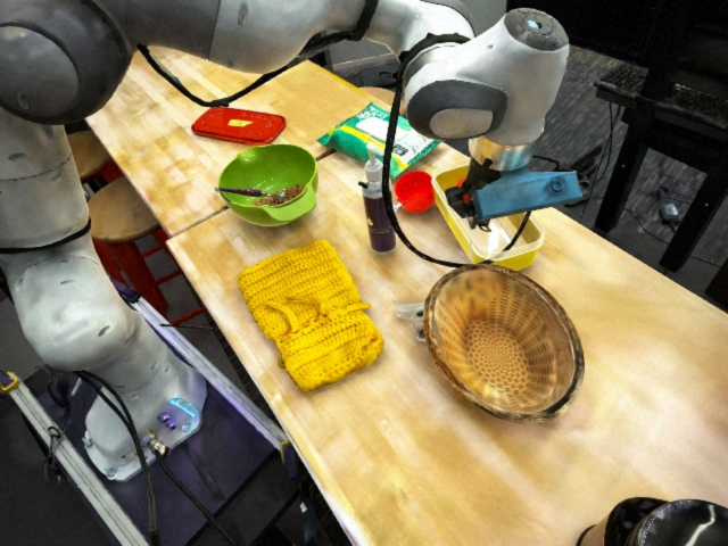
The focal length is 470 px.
> At what distance from the camera does the green bowl @ x=278, y=168 appear?
Looks like 95.7 centimetres.
> Can you tell me whether pixel x=579, y=440 or the yellow cloth @ x=287, y=288 is closer to the camera?
Pixel x=579, y=440, I think.
> The brown wicker basket @ x=528, y=382 is how far from the camera?
Looks like 61.1 centimetres.
> Need depth of the red measuring cup @ x=411, y=187 from the camera.
It's about 90.6 centimetres away.
> Can you tell how far the red flat lid @ x=241, y=122 is from the camera?
Looks like 113.7 centimetres.
> Estimate the distance between the camera and pixel x=35, y=115.
Somewhere near 38.8 centimetres.
